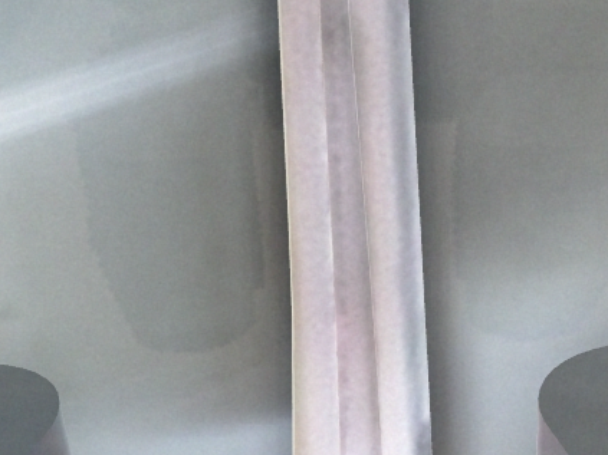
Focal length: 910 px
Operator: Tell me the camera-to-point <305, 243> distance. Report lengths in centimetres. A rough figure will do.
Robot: 9
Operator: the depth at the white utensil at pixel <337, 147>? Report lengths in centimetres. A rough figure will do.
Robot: 9
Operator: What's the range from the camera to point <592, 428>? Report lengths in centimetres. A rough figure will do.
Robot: 6
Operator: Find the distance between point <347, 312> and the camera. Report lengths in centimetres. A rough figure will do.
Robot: 10
